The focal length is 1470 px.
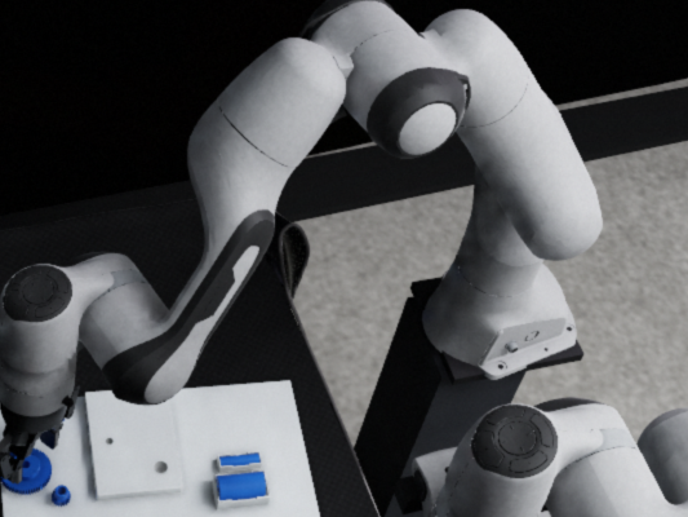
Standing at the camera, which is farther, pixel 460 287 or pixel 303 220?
pixel 303 220

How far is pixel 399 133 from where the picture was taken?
1.505 metres

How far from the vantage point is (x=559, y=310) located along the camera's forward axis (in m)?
2.036

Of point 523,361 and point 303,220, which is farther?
point 303,220

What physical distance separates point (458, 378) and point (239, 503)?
1.210ft

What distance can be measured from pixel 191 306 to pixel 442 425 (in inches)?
27.77

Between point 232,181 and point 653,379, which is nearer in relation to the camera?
point 232,181

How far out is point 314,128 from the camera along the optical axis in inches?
59.66

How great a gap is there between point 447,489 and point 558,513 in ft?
0.321

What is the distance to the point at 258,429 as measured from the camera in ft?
6.270

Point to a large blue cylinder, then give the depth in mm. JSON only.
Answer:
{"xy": [227, 490], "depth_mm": 1814}

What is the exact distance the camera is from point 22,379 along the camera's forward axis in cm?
158.5

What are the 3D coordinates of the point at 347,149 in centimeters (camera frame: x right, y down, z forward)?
(0.9, -24.9, 335.7)

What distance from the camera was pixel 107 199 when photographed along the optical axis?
3.112 meters

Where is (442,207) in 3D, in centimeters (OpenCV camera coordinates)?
(22.0, -11.5, 329.8)

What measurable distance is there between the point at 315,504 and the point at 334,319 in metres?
1.205

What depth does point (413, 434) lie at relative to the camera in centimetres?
215.9

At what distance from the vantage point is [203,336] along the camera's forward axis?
1.571 meters
